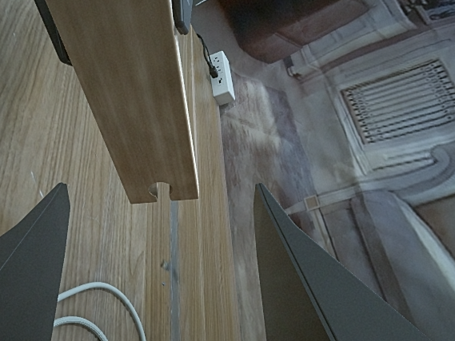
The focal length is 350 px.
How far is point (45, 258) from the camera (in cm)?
11.8
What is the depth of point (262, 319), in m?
0.654
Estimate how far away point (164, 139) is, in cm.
15.7
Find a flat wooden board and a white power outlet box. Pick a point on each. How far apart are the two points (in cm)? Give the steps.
Flat wooden board: at (133, 120), depth ≈ 14.9 cm
White power outlet box: at (221, 89), depth ≈ 91.7 cm
Gap in the image plane ≈ 22.3 cm
Depth gap = 91.7 - 14.9 = 76.8 cm
Straight-line distance = sqrt(gap in the image plane^2 + depth gap^2) = sqrt(22.3^2 + 76.8^2) = 80.0 cm
